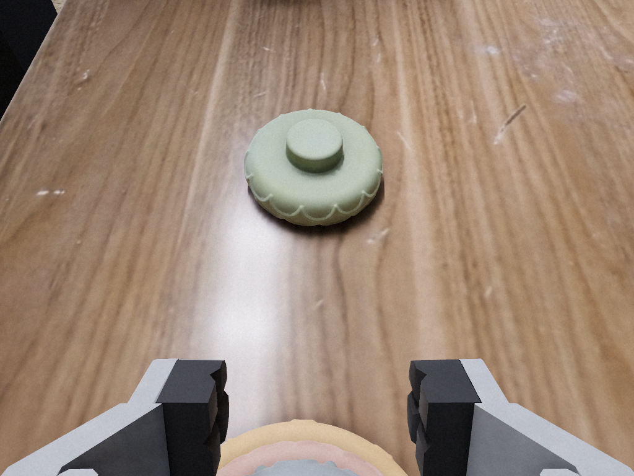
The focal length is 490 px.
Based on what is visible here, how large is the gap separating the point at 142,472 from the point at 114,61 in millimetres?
264

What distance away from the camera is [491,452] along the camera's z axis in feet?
0.279

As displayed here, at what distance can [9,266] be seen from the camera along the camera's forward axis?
212 mm

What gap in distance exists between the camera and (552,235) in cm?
22.9

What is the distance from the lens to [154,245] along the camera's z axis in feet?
0.722

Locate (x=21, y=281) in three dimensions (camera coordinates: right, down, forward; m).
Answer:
(-0.126, 0.018, 0.209)

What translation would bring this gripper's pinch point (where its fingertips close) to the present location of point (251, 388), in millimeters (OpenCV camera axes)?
(-25, 25, 79)

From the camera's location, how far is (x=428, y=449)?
0.297 feet

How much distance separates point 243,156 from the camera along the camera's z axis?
9.85 inches

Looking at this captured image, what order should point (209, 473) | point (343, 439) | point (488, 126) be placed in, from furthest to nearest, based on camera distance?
point (488, 126) > point (343, 439) > point (209, 473)

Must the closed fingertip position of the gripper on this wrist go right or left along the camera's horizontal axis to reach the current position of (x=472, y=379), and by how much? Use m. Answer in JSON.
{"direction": "right", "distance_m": 0.030}

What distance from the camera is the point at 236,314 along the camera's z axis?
0.203 meters

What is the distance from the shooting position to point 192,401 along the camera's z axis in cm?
8.8

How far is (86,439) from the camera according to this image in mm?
77

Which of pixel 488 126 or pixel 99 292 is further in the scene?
pixel 488 126

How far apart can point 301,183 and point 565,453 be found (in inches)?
6.38

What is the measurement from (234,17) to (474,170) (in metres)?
0.182

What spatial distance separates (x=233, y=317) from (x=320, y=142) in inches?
3.36

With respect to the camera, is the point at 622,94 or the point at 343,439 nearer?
the point at 343,439

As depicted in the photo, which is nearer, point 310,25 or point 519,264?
point 519,264

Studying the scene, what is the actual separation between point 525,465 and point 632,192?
0.705 feet

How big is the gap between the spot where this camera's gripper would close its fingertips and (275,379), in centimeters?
8.5

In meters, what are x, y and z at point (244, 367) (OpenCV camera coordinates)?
(-0.028, 0.051, 0.191)

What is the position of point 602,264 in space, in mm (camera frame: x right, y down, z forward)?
(129, 12, 221)

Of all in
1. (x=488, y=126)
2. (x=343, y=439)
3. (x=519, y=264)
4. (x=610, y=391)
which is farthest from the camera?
(x=488, y=126)

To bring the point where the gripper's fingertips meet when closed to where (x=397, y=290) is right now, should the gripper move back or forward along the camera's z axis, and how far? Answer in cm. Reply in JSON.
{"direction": "forward", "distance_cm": 10.3}
